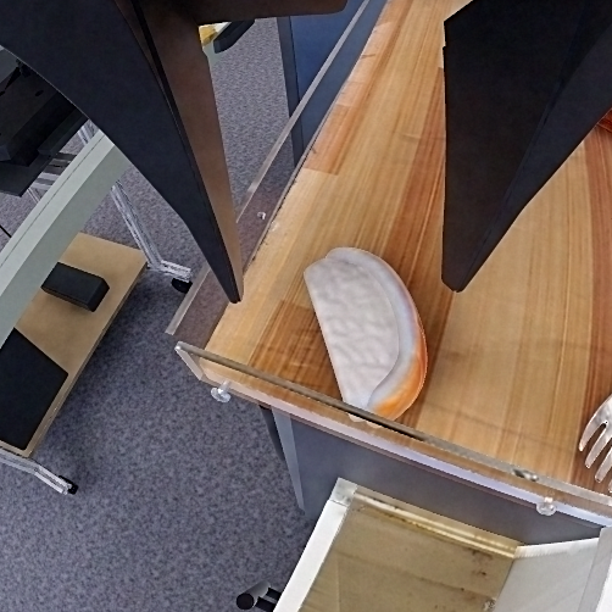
<question>What's farther from the viewpoint: the spot at (165, 289) or the spot at (400, 53)?</question>
<answer>I'd go with the spot at (165, 289).</answer>
<question>Which one is closer up, the spot at (330, 123) or the spot at (157, 216)?</question>
<answer>It looks like the spot at (330, 123) is nearer.</answer>
<question>What's the camera's distance to the spot at (87, 505) in cm?</question>
<answer>The spot at (87, 505) sits about 67.1 cm away.</answer>
<question>If you measured straight from the spot at (157, 216) to the spot at (87, 505) with a ruler, what would you get in cm?</question>
<answer>Around 64.3 cm.</answer>
<question>Depth check: which is nearer the camera, the spot at (124, 568) or the spot at (611, 473)?</question>
<answer>The spot at (611, 473), I think.</answer>
<question>Give an estimate of the distance between the spot at (330, 123) and the spot at (165, 289). Report lengths in cm.</question>
<answer>Just about 73.4 cm.</answer>
